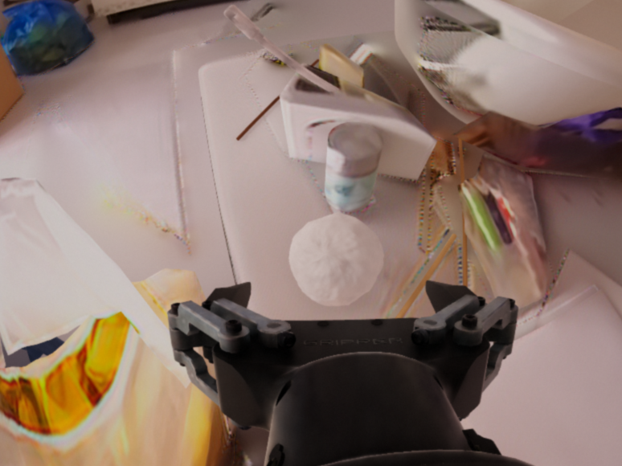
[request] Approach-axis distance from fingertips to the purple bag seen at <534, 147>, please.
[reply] Approximately 137 millimetres.
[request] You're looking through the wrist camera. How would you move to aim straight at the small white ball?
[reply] About 12 millimetres left and 13 millimetres up.
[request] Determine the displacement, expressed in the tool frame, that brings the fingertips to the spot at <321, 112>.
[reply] The fingertips will meet the spot at <321, 112> after a gripper-frame move of 10 millimetres left, 117 millimetres up and 120 millimetres forward.
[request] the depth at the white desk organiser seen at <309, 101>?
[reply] Close to 334 millimetres.
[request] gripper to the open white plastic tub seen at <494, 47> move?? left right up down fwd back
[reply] About 124 millimetres right, 166 millimetres up and 46 millimetres forward.
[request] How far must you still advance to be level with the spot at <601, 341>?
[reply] 14 millimetres from the fingertips.
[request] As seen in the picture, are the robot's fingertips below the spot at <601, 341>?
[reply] No.
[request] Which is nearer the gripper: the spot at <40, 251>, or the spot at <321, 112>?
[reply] The closer one is the spot at <321, 112>.
